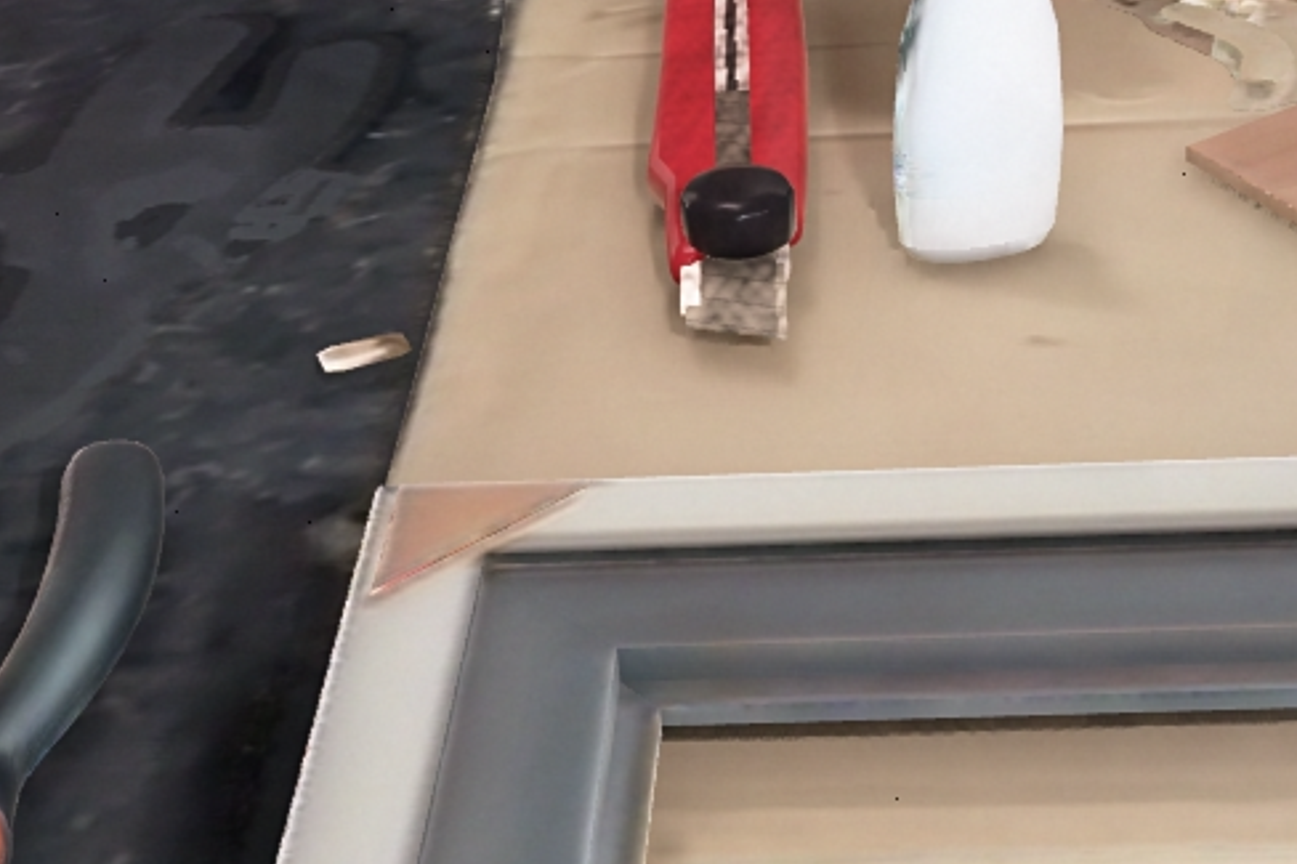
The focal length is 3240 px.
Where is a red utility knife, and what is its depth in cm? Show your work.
Position in the image: (724, 275)
Edges: (651, 138), (807, 138)
Apparent span = 807 − 651 = 156 px
Real span ≈ 3.0 cm
Distance from the camera = focal length × real span / apparent span = 3240 × 3.0 / 156 = 62.3 cm
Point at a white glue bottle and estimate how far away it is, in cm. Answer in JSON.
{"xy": [958, 126], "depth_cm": 59.1}
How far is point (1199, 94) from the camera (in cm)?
66.0
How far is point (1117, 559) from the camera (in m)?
0.479
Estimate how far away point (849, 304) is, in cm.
59.4
